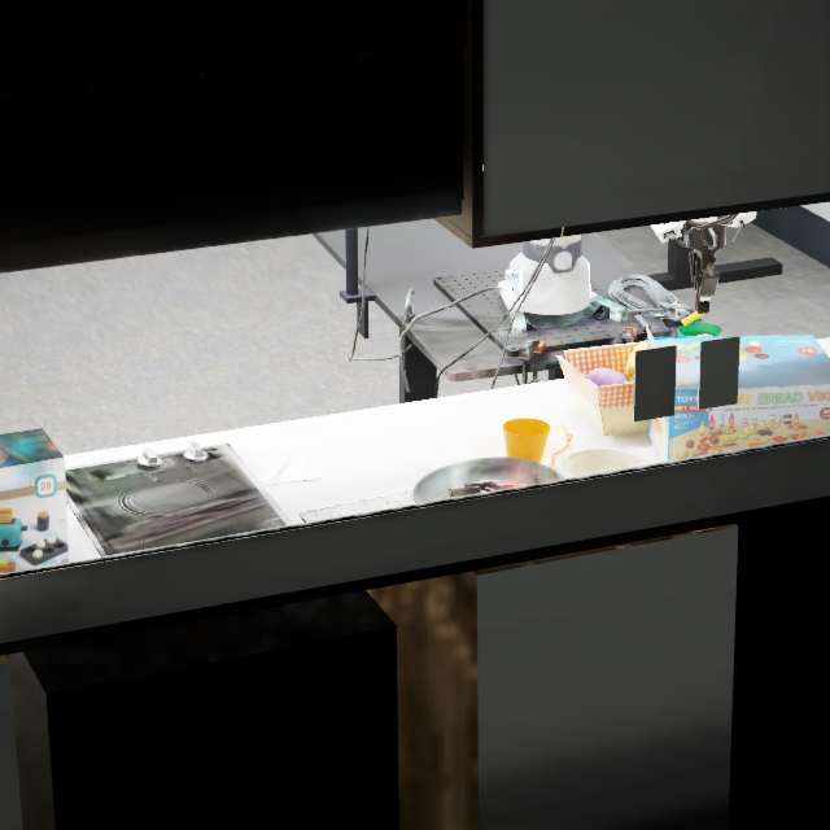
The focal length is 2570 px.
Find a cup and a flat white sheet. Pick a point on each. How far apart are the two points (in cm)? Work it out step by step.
Cup: at (524, 441), depth: about 421.4 cm
Flat white sheet: at (289, 466), depth: about 430.0 cm
Difference in the image plane: about 39.1 cm
Depth difference = 430.0 - 421.4 = 8.6 cm
Distance = sqrt(difference in the image plane^2 + depth difference^2) = sqrt(39.1^2 + 8.6^2) = 40.0 cm
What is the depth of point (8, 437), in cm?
379.5
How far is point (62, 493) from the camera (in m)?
3.74
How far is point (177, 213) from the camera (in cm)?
359.7
